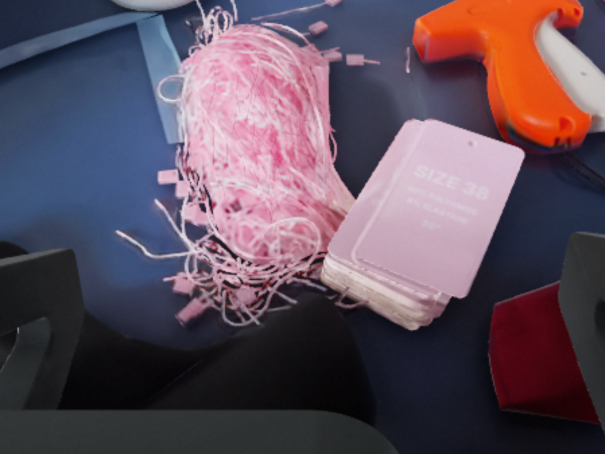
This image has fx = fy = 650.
Question: between pixel x=580, y=315 and pixel x=443, y=18 which is further from camera
Answer: pixel x=443, y=18

Question: What's the distance from my viewpoint to pixel x=35, y=264 in cm?
Answer: 10.0

Question: What's the camera's distance to pixel x=422, y=154 in cm?
Answer: 28.9

Question: Range to pixel x=50, y=315 in cm?
Answer: 10.6

Question: Which one is less deep in the scene, pixel x=11, y=278 or pixel x=573, y=147?
Answer: pixel x=11, y=278

Question: For the log: distance between pixel x=580, y=315 and pixel x=422, y=154 in cm?
Answer: 18.4

